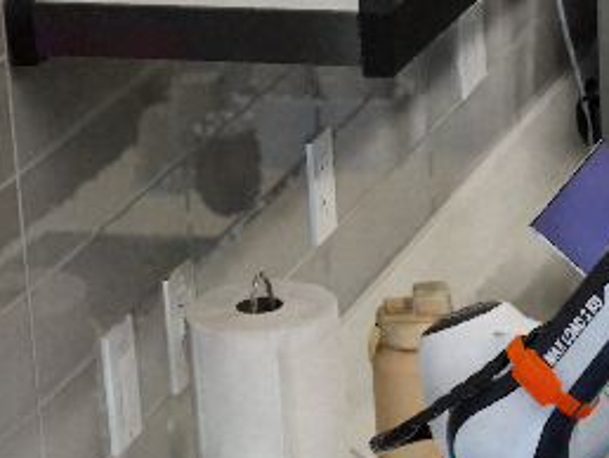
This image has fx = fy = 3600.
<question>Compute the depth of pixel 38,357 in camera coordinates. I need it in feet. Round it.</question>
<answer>About 10 feet from the camera.</answer>
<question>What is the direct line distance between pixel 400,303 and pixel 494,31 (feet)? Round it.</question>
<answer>About 3 feet.</answer>
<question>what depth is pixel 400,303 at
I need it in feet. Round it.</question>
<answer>About 11 feet from the camera.</answer>
